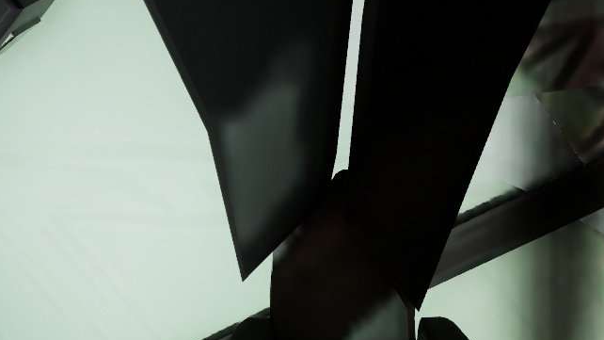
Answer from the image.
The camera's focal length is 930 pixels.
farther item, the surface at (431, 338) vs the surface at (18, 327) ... the surface at (18, 327)
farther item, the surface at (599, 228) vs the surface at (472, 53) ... the surface at (599, 228)
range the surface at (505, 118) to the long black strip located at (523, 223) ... 0.7 in
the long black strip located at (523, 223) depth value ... 6.1 in
